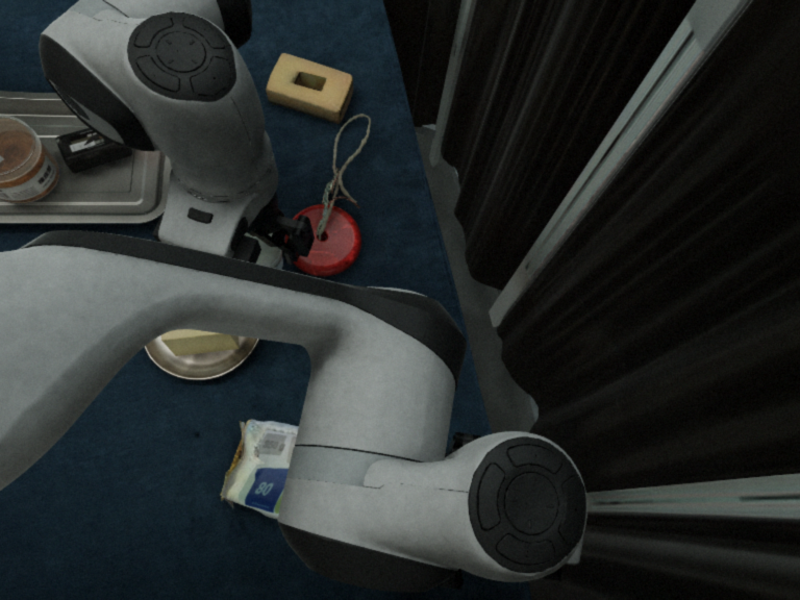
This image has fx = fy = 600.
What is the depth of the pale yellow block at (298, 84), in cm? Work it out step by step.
True size ~ 11.2 cm
Edge pixels: (269, 76), (349, 100)
Size in pixels = sqrt((349 - 269)**2 + (100 - 76)**2) = 84 px
Depth = focal length * true size / size in pixels = 600 * 11.2 / 84 = 80.0 cm
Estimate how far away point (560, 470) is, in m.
0.328
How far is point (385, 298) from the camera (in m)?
0.368
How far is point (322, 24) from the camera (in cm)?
90.9
